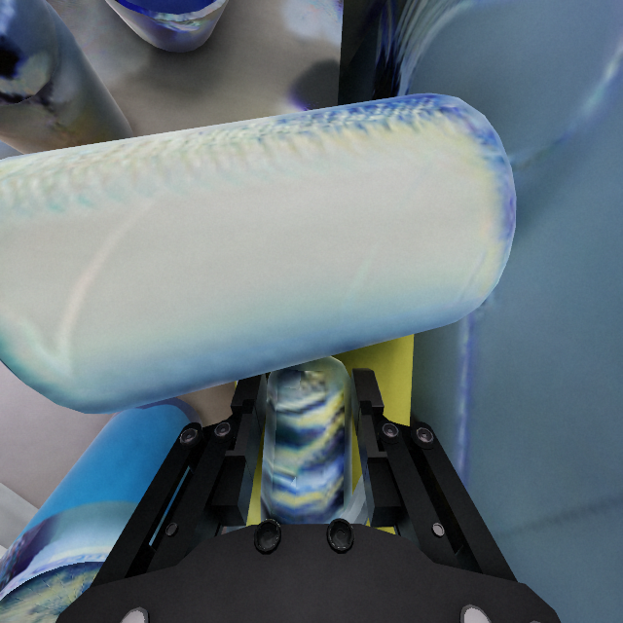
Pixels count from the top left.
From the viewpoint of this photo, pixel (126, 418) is 0.166 metres away.
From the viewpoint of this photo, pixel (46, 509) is 0.106 metres away.
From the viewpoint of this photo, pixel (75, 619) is 0.049 metres away.
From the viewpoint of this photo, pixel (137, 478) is 0.120 metres away.
